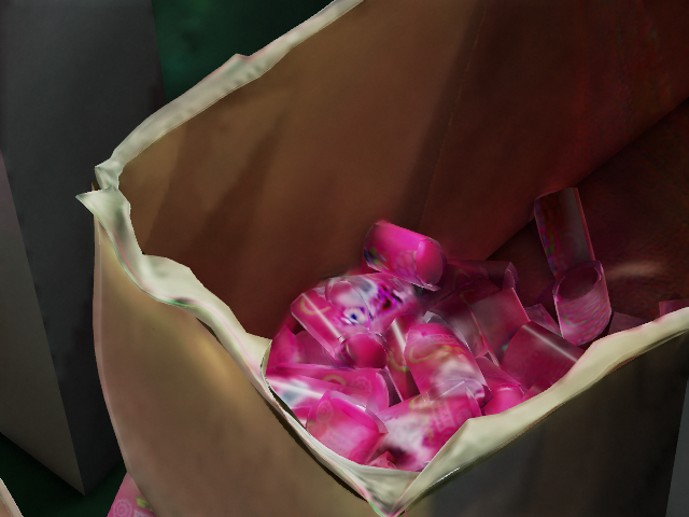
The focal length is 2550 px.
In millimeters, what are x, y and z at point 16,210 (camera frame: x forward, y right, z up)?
(1621, -209, 31)

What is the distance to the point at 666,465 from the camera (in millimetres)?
1413

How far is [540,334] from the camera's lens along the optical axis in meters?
1.57

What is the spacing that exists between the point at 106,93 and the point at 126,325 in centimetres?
29.7

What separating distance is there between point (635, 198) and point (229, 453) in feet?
1.59

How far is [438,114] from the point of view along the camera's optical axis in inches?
61.13

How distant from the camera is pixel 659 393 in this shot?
1327 mm

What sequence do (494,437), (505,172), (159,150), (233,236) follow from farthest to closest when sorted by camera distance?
(505,172), (233,236), (159,150), (494,437)

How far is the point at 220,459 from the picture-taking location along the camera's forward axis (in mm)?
1372

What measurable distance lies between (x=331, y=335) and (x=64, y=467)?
0.45 meters

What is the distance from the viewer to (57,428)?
1.87 m

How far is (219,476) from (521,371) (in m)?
0.26

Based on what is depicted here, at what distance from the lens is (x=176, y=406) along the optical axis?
4.533 ft

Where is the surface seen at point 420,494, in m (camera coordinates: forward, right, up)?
(1.240, 0.037, -0.115)

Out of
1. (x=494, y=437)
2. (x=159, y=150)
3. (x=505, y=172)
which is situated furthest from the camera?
(x=505, y=172)

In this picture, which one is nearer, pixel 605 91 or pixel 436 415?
pixel 436 415

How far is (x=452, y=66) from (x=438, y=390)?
195 mm

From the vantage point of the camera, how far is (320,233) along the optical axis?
1.55 metres

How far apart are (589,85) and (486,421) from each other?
469 mm

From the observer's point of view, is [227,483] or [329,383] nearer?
[227,483]

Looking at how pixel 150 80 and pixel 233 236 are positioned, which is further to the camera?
pixel 150 80

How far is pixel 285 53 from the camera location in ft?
4.57

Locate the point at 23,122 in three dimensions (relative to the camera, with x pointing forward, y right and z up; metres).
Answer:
(1.568, -0.198, 0.084)
